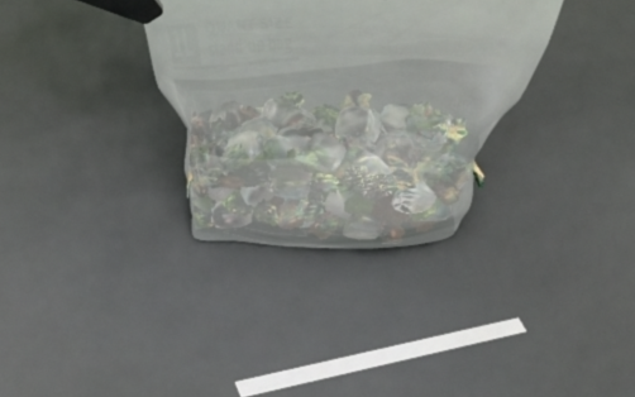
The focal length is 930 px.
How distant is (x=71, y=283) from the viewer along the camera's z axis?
18.57 inches

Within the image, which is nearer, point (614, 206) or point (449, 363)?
point (449, 363)

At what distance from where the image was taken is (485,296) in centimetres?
48.8

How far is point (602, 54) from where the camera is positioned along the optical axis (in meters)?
0.644

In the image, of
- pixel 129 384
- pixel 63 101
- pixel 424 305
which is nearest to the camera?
pixel 129 384

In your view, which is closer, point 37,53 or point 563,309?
point 563,309

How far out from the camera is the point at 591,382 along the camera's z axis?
1.496 feet

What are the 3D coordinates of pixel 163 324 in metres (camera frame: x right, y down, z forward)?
(-0.076, 0.063, 0.459)

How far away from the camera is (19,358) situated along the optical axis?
438 millimetres

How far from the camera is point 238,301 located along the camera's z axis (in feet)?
1.551

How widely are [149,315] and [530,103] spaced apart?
0.286 m

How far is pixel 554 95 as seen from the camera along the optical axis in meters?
0.610

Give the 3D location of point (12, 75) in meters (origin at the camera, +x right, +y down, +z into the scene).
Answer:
(-0.193, -0.078, 0.584)

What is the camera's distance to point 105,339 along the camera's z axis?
0.450 metres

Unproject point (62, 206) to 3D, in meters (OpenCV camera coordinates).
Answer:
(-0.141, 0.004, 0.509)

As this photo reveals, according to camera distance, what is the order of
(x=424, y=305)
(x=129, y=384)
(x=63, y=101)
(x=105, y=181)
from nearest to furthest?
(x=129, y=384) < (x=424, y=305) < (x=105, y=181) < (x=63, y=101)

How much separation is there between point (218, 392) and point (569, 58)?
349mm

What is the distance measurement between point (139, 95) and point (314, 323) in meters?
0.202

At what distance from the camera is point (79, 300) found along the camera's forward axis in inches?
18.30

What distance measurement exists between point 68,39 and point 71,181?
0.439 feet

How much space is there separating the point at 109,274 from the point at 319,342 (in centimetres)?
11.5

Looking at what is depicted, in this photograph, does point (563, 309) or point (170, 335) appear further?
point (563, 309)

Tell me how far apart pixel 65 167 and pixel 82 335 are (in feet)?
0.396
